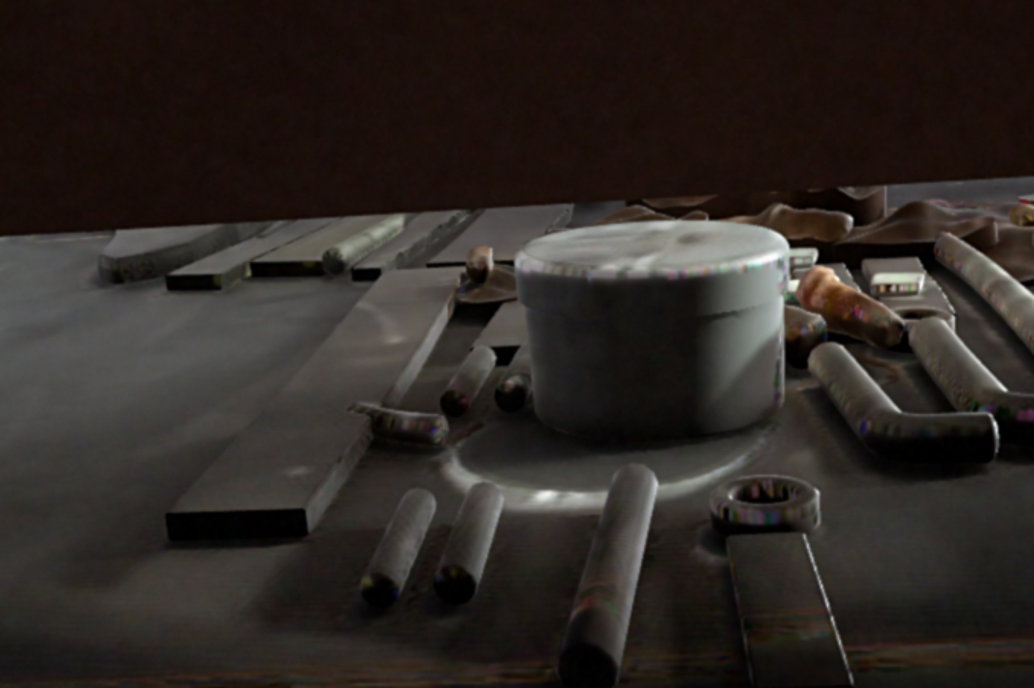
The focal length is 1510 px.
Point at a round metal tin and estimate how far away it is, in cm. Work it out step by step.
Pixel: (599, 332)
Opposite edges: (526, 331), (784, 331)
Span in pixels = 784 - 526 = 258 px
True span ≈ 5.0 cm
Distance = focal length · true span / span in pixels = 1510 · 5.0 / 258 = 29.3 cm
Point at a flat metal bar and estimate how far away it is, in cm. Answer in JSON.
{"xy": [775, 585], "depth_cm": 21.1}
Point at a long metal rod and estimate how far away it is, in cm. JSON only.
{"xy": [1005, 296], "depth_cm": 35.3}
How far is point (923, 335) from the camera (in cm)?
32.0
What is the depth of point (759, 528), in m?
0.233
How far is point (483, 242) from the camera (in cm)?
47.6
